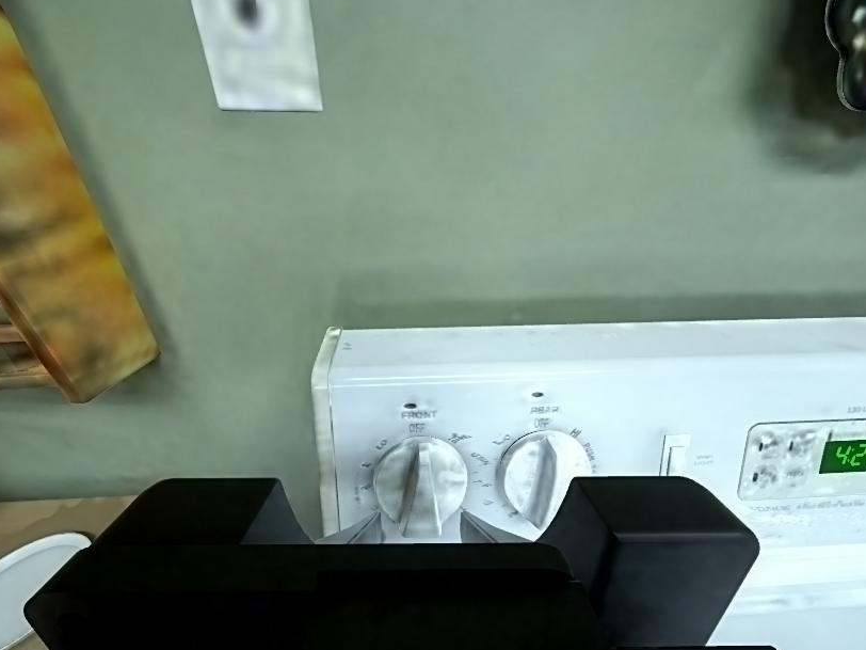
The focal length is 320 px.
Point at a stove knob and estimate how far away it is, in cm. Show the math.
Location: (414, 475)
Edges: (394, 521), (445, 441)
Apparent span = √((445 − 394)² + (521 − 441)²) = 95 px
True span ≈ 5.3 cm
Distance from the camera = focal length × true span / apparent span = 320 × 5.3 / 95 = 17.9 cm
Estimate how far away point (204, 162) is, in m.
0.23
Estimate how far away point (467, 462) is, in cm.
18.6
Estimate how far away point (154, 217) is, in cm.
24.6
